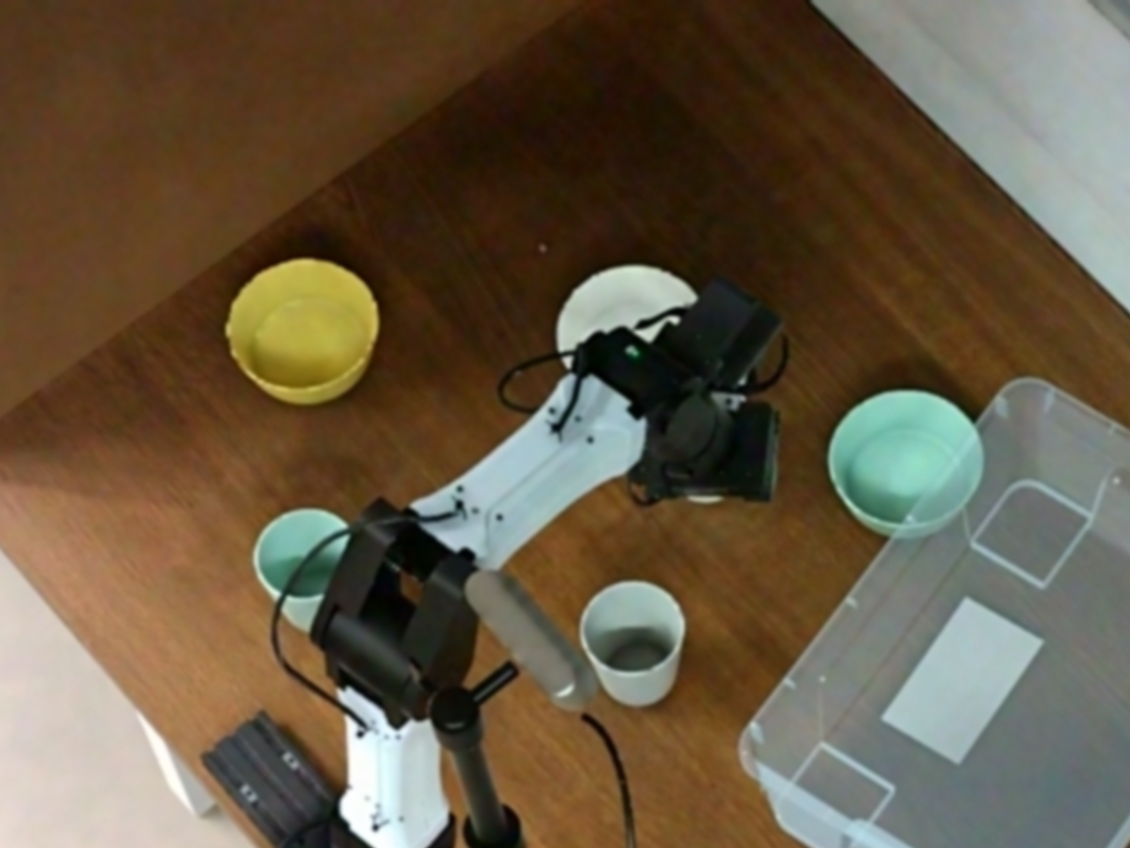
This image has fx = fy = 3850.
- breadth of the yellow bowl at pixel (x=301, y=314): 0.1 meters.
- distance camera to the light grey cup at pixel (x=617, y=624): 2.9 meters.
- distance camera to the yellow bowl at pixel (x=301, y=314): 3.1 meters.
